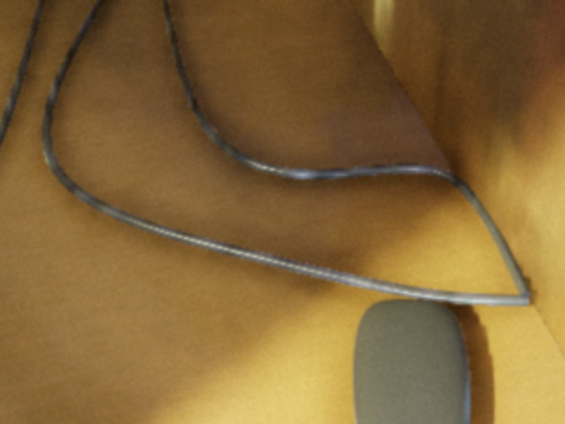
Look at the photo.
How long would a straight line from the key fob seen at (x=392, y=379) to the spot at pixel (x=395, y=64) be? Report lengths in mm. roughly 157 mm
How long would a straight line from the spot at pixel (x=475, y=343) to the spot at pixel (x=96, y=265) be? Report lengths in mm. roughly 125 mm
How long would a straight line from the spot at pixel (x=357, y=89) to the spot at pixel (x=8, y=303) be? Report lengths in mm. roughly 155 mm
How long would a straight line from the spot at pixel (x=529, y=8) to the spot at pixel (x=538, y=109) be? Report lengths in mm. roughly 29 mm
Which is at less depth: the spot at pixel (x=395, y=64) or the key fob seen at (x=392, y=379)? The key fob seen at (x=392, y=379) is in front.
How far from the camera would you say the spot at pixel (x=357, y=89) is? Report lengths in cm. Roughly 33.8 cm.
